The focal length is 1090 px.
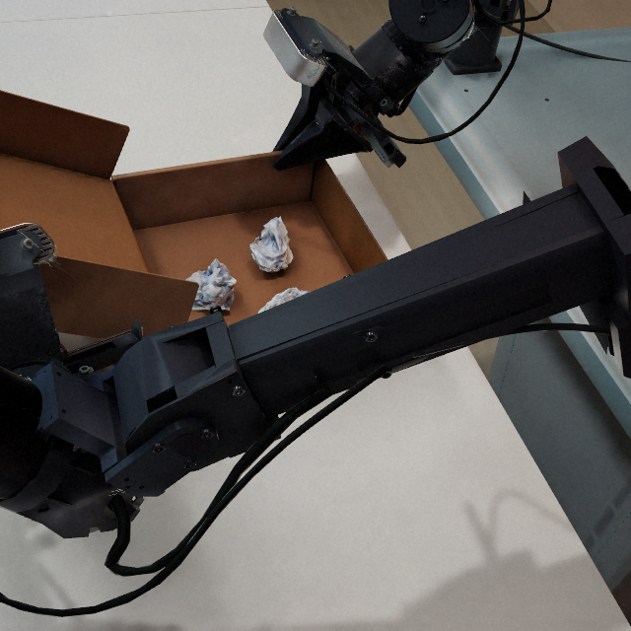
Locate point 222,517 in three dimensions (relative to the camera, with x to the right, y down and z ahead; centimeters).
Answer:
(-6.4, 13.9, 74.7)

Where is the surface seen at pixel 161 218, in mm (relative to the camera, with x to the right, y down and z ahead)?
(-133, -84, 938)

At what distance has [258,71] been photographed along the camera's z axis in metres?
1.141

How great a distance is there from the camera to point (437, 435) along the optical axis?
0.824m

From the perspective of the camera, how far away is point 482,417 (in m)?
0.843

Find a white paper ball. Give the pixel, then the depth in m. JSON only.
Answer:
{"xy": [273, 239], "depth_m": 0.909}

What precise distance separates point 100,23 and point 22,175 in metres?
0.402

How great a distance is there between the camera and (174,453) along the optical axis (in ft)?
1.742

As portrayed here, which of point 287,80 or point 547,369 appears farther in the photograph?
point 547,369

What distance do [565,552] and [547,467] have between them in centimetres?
54.9

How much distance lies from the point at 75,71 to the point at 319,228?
325 millimetres

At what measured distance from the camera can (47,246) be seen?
23.92 inches

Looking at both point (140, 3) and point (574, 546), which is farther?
point (140, 3)

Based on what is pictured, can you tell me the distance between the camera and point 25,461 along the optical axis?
512 mm

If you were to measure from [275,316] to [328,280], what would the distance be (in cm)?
39.0

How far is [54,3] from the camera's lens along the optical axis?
46.51 inches

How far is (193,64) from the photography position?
113.3cm

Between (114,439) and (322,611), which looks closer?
(114,439)
